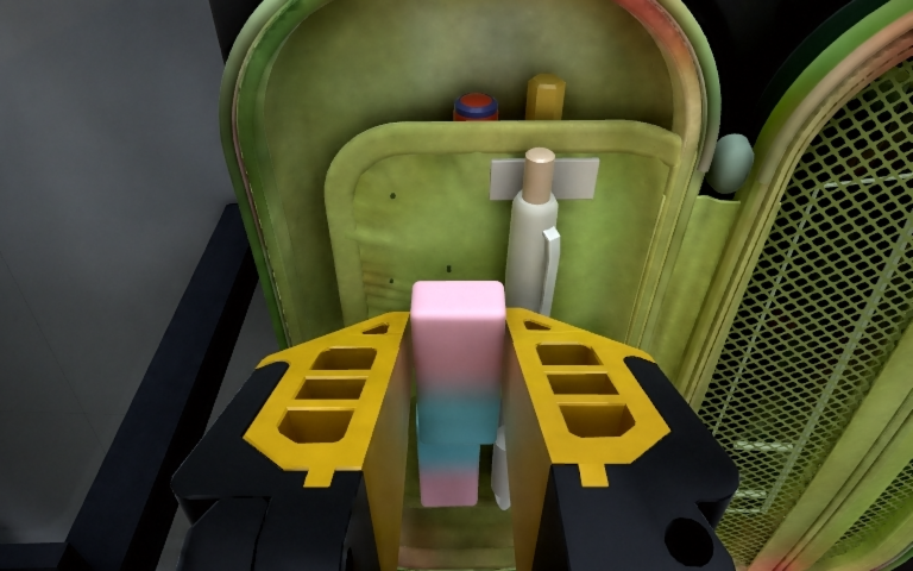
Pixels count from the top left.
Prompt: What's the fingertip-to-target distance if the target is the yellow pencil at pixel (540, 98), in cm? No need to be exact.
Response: 6 cm.

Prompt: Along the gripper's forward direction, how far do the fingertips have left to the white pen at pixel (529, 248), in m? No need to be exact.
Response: 0.01 m.

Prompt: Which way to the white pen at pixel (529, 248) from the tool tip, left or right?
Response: Right.

